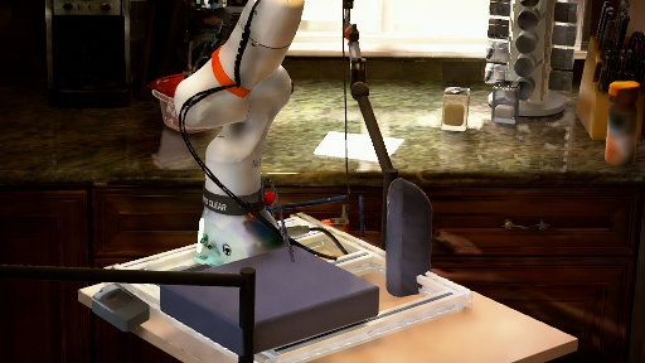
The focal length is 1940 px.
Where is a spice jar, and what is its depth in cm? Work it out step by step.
Pixel: (459, 109)
Opposite edges: (453, 131), (457, 87)
Span in the image = √((457 − 453)² + (131 − 87)²) = 44 px
Actual span ≈ 10.1 cm
Depth = focal length × actual span ÷ span in the image = 1940 × 10.1 ÷ 44 = 445.3 cm
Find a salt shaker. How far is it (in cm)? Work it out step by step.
Pixel: (504, 97)
Opposite edges: (504, 123), (506, 80)
Span in the image = √((506 − 504)² + (123 − 80)²) = 43 px
Actual span ≈ 9.8 cm
Depth = focal length × actual span ÷ span in the image = 1940 × 9.8 ÷ 43 = 442.1 cm
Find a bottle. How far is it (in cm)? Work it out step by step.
Pixel: (622, 119)
Opposite edges: (619, 166), (624, 80)
Span in the image = √((624 − 619)² + (166 − 80)²) = 86 px
Actual span ≈ 18.8 cm
Depth = focal length × actual span ÷ span in the image = 1940 × 18.8 ÷ 86 = 424.1 cm
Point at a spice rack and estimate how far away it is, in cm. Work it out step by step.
Pixel: (530, 63)
Opposite edges: (486, 55), (574, 60)
Span in the image = √((574 − 486)² + (60 − 55)²) = 88 px
Actual span ≈ 20.6 cm
Depth = focal length × actual span ÷ span in the image = 1940 × 20.6 ÷ 88 = 454.1 cm
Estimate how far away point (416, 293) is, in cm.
384.4
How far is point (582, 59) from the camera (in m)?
4.773
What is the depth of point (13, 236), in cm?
418.5
